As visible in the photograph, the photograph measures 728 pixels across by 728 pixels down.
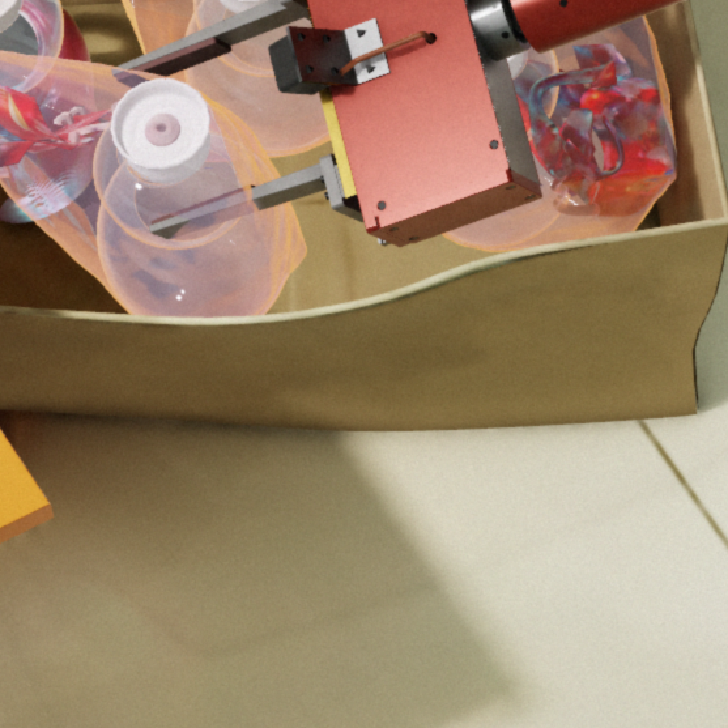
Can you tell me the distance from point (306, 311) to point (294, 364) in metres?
0.100

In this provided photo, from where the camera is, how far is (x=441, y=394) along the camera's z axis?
1787 millimetres

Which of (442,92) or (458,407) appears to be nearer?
(442,92)

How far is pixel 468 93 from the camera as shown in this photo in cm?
161.7

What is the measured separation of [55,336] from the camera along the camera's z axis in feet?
5.552

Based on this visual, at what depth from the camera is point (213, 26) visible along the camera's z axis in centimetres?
168.4

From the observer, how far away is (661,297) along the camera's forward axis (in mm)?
1715

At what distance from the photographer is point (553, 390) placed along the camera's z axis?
1.793 metres

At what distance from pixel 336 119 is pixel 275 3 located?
6.9 centimetres

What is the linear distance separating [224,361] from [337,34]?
0.184 m

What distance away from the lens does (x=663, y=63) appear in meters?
1.791

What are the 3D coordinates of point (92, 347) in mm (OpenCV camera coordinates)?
(-130, -8, 1707)

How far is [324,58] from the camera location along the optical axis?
64.10 inches

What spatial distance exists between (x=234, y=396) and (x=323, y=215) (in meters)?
0.131

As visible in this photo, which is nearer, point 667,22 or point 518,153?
point 518,153

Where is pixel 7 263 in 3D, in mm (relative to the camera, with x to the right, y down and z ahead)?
(-186, -52, 1855)
